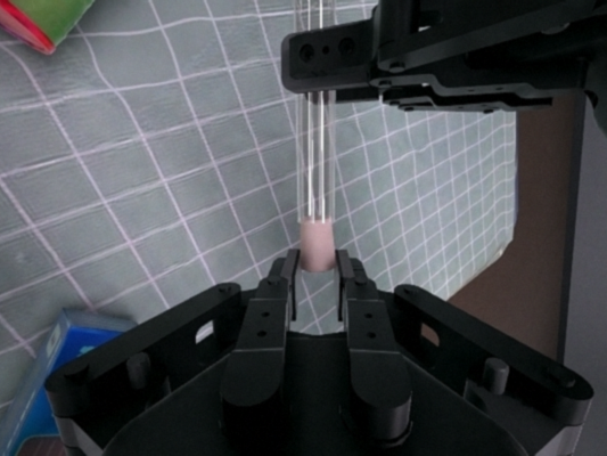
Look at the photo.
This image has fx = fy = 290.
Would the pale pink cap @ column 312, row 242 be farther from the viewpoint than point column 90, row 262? no
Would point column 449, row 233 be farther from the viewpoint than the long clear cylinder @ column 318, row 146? yes
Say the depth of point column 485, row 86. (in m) I'd say 0.093 m.
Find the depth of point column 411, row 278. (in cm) Approximately 48.0 cm.
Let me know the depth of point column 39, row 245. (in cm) Close to 22.4 cm.
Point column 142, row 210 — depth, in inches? Depth: 10.0 in.
